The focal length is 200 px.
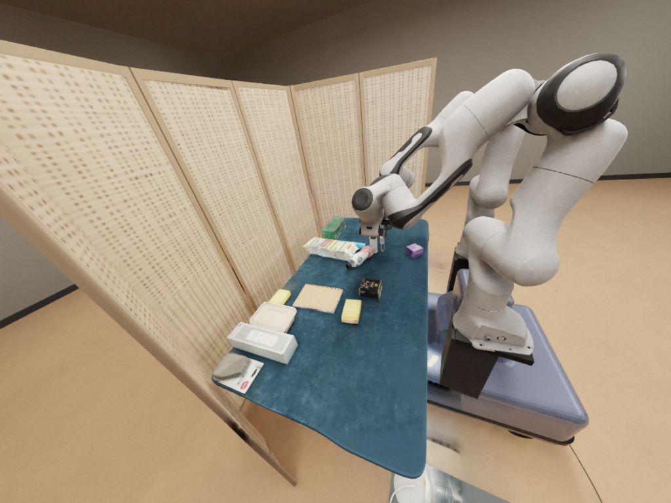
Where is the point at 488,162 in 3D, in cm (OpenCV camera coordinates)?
(62.4, -36.2, 82.4)

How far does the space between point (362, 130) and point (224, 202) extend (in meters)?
1.18

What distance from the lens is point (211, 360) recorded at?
41.38 inches

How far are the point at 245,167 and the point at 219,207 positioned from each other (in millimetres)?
324

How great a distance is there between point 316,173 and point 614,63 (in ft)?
5.42

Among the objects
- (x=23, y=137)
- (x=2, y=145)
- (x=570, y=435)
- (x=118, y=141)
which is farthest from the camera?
(x=570, y=435)

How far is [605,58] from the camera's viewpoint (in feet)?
1.06

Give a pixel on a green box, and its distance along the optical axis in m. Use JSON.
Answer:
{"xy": [335, 226], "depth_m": 1.402}

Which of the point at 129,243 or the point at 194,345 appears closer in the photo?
the point at 129,243

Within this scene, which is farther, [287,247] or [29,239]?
[287,247]

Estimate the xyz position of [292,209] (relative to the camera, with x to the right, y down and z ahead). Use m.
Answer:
(-0.357, -0.346, 1.681)

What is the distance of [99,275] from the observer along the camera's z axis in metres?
0.43

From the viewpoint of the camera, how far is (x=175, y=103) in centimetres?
89.2

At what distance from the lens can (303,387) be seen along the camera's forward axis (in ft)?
2.12

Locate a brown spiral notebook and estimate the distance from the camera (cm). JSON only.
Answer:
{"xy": [324, 295], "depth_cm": 96.5}

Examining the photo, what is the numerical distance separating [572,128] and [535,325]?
1.10 metres

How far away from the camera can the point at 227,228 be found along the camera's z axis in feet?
3.88

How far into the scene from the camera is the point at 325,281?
1.07m

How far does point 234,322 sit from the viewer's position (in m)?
1.23
